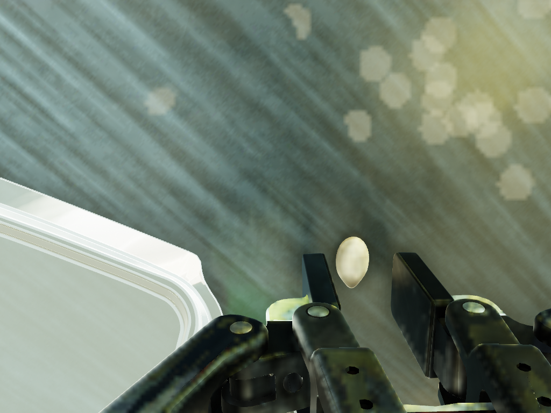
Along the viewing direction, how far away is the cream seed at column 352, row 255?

Roughly 17.9 cm.

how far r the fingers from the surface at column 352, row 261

1.2 cm away.

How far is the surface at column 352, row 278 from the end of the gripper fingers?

I estimate 1.3 cm.

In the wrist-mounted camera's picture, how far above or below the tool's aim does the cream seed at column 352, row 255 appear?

I'd say 0.4 cm up.

